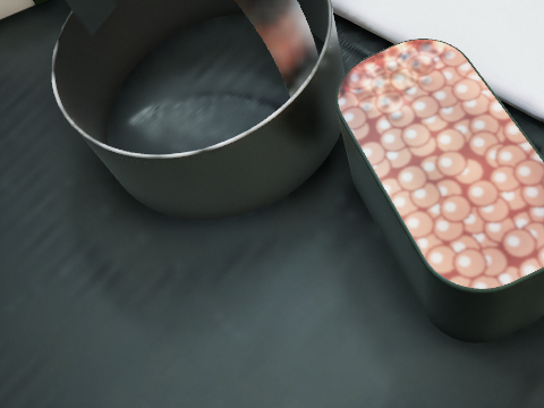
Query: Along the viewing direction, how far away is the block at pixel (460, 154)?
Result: around 14.1 centimeters
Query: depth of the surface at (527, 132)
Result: around 17.7 centimeters
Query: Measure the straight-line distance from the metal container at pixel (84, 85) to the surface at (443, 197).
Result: around 11.0 centimeters
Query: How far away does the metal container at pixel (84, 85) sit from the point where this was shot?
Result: around 19.6 centimeters
